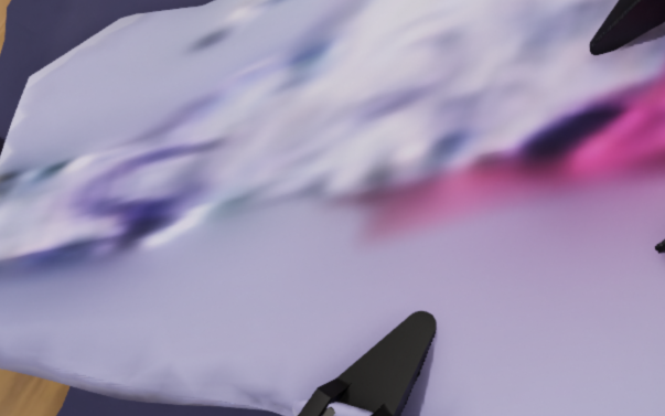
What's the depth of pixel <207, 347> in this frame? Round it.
31 cm
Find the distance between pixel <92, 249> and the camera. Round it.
34 cm
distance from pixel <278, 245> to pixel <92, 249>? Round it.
6 cm
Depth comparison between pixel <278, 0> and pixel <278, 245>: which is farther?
pixel <278, 0>
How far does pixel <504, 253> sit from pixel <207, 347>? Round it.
9 cm
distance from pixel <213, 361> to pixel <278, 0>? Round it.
14 cm
